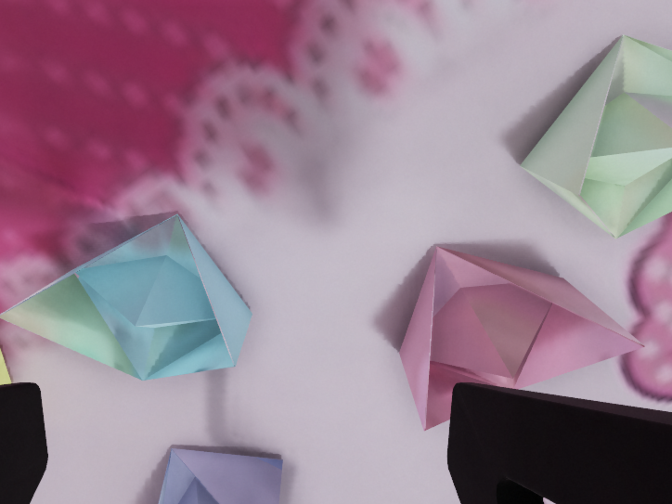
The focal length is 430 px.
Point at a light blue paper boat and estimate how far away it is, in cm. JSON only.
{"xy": [125, 315], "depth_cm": 10.3}
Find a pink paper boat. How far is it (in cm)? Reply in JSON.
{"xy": [473, 304], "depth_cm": 11.7}
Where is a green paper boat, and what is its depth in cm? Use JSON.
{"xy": [657, 159], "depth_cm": 9.7}
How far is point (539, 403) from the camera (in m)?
0.04
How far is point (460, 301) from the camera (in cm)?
11.9
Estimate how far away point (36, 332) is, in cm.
10.2
